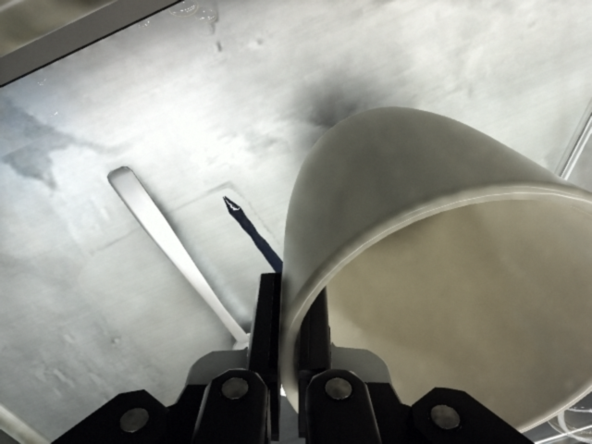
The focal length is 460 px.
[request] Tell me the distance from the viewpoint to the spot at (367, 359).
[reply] 0.098 meters
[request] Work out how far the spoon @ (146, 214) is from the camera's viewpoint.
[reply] 0.208 meters
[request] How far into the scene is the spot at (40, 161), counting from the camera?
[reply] 0.193 meters
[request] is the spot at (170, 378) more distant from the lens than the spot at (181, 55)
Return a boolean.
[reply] True
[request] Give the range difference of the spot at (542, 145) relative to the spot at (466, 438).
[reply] 0.142 meters
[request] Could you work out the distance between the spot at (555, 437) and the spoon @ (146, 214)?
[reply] 0.343 meters
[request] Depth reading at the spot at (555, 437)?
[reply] 0.347 meters
